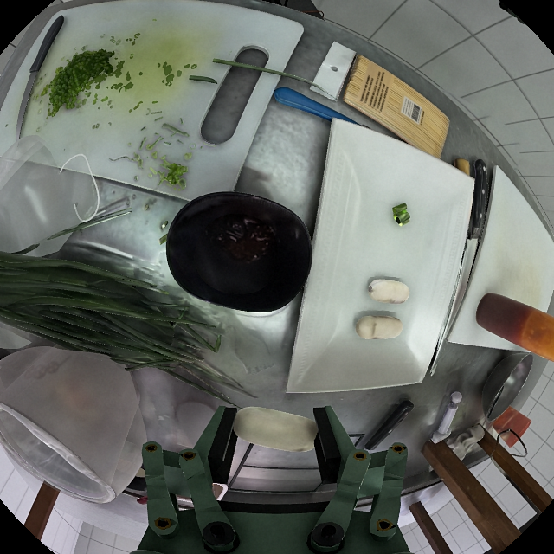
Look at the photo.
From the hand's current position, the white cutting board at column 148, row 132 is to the left.
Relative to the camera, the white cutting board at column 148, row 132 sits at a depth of 0.190m.
